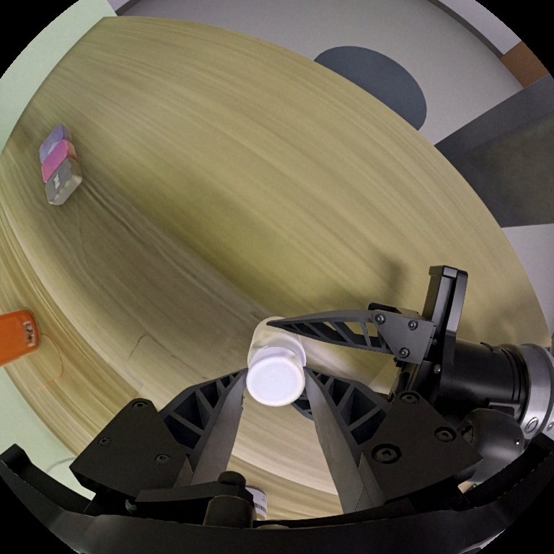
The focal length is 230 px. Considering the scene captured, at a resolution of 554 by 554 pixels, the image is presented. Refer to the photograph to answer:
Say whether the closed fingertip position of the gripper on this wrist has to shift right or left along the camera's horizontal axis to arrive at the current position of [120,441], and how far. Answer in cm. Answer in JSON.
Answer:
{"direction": "left", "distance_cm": 3.4}

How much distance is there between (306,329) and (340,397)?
0.055 meters

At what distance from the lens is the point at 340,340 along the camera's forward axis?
0.392 ft

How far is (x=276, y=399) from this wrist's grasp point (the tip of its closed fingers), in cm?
1.5

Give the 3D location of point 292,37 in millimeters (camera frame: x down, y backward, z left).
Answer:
(-1296, -791, -84)

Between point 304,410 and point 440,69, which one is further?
point 440,69

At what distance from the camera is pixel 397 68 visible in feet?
1.298

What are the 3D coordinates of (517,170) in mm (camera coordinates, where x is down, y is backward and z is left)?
(-101, -121, -228)

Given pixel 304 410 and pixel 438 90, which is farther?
pixel 438 90

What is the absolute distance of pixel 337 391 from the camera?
0.085 meters

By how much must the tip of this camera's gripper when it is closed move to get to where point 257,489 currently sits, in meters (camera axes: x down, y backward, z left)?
(0.179, -0.065, 0.020)

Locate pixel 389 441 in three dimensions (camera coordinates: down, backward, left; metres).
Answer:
(0.035, -0.037, -0.024)

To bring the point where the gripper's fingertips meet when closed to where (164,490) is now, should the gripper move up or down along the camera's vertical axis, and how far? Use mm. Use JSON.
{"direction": "up", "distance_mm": 17}

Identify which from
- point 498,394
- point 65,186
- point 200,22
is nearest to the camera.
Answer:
point 498,394

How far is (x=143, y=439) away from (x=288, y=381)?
73 millimetres

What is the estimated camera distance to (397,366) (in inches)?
4.97

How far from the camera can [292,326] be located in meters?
0.136

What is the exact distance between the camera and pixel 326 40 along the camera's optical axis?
2.601ft

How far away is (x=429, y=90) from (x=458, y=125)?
0.257m

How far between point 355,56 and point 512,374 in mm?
707

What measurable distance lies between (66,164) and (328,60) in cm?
60.1

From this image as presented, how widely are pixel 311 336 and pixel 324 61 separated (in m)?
0.632

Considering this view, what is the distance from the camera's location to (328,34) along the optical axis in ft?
2.584

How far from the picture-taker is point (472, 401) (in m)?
0.076

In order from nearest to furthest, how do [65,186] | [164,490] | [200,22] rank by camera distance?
1. [164,490]
2. [65,186]
3. [200,22]

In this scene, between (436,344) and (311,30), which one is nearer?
(436,344)

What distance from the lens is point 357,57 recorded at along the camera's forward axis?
1.293 feet
